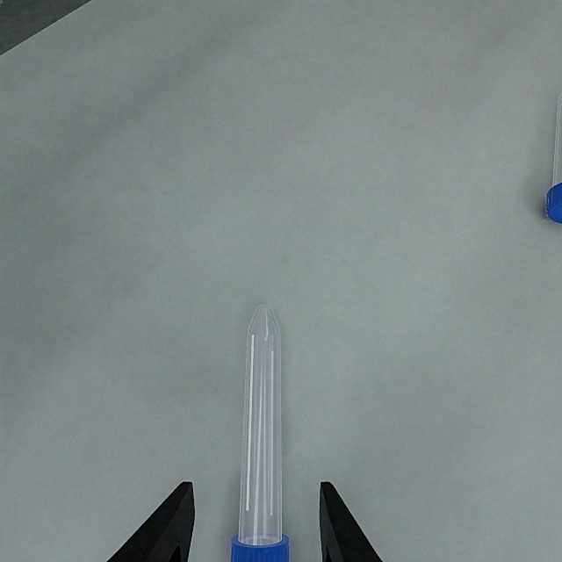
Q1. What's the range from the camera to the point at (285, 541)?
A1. Around 12.4 centimeters

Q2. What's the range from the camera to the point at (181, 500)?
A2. Around 9.1 centimeters

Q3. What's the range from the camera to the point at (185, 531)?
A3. Around 9.5 centimeters

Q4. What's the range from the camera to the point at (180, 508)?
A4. Around 9.0 centimeters

